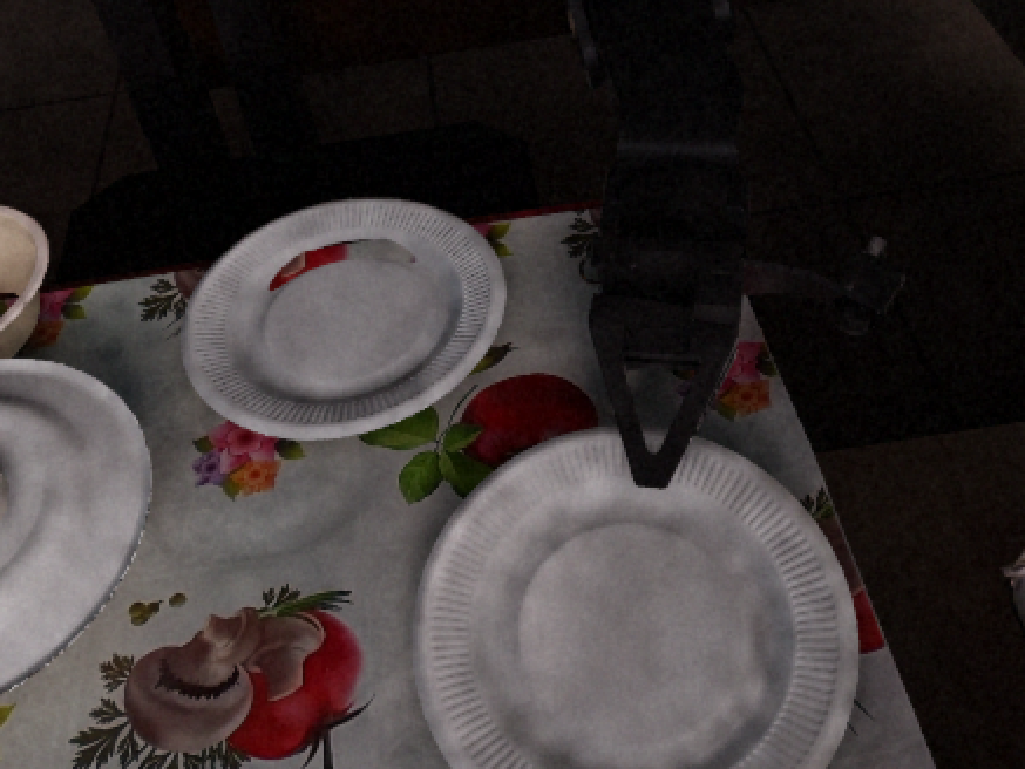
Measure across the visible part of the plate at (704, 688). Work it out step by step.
Physical size ≈ 18.1 cm
Edges: (412, 647), (857, 647)
Size in the image = 857 − 412 = 445 px
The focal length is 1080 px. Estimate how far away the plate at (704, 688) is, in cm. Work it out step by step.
Depth = focal length × physical size ÷ size in the image = 1080 × 18.1 ÷ 445 = 43.9 cm
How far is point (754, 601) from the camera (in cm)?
46.2
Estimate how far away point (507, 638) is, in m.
0.465
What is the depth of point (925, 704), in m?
1.119
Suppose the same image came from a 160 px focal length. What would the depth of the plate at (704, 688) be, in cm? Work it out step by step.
Depth = focal length × physical size ÷ size in the image = 160 × 18.1 ÷ 445 = 6.5 cm
